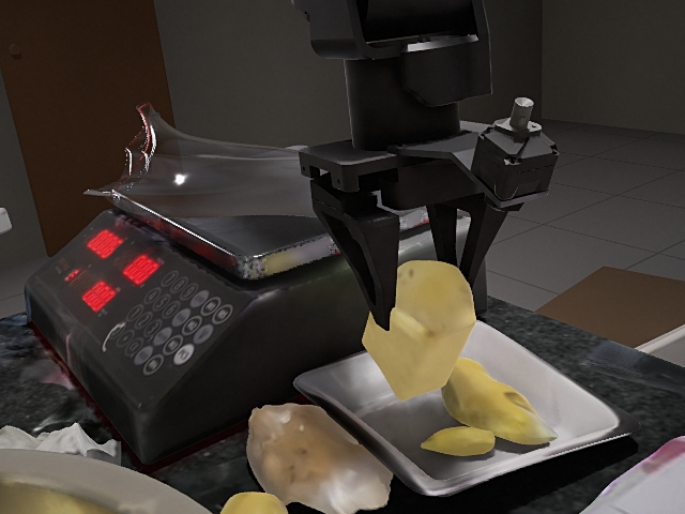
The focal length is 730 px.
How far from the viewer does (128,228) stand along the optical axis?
63.3cm

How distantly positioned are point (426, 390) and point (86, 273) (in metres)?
0.334

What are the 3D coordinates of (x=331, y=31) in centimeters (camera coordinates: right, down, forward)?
(-0.5, -10.9, 35.1)

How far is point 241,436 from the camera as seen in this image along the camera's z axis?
1.546ft

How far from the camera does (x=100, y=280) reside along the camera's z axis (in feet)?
1.941

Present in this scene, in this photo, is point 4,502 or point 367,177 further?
point 367,177

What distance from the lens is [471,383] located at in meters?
0.458

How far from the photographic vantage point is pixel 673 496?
1.176 ft

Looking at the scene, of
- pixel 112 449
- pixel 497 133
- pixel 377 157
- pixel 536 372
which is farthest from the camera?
pixel 536 372

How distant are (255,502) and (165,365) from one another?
13.0cm

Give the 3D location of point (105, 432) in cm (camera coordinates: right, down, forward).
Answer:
(-15.9, 11.8, 49.0)

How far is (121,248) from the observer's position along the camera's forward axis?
2.009 feet

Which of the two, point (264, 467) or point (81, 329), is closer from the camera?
point (264, 467)

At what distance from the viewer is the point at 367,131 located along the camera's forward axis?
0.364m

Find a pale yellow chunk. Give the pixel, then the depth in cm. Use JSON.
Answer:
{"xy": [442, 314], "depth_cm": 38.9}

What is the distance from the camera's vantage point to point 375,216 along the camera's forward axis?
35.7 centimetres

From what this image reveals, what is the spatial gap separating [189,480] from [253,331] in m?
0.097

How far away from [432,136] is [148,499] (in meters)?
0.214
